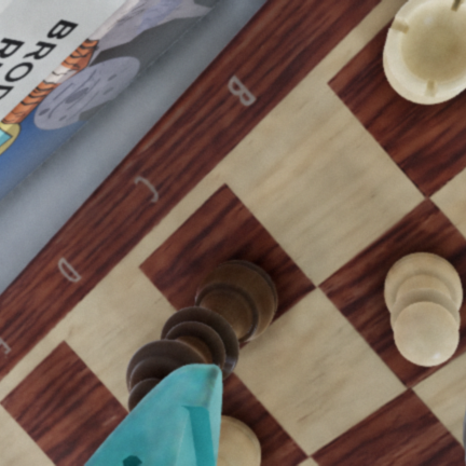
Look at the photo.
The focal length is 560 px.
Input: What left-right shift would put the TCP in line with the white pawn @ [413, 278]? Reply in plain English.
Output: Roughly 13 millimetres right for the white pawn @ [413, 278].
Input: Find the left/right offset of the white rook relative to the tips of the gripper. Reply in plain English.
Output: Probably 9 millimetres right.
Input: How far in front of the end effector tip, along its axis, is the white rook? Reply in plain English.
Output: About 30 millimetres.
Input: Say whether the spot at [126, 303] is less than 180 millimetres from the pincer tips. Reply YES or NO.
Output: YES
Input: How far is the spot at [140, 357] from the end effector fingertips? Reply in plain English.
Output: That's about 40 millimetres.
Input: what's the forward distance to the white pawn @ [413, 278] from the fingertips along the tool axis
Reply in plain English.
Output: 39 millimetres from the fingertips.
